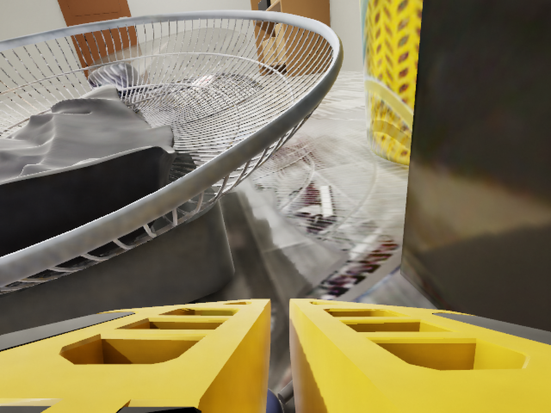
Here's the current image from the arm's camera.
| distance, fingertips to pixel [409, 37] | 314 mm |
| pixel [480, 46] gripper-relative location | 71 mm right / 79 mm up / 42 mm forward |
| pixel [295, 175] in-plane TCP correction | 24 mm right / 21 mm up |
| distance from camera to pixel [295, 175] | 367 mm |
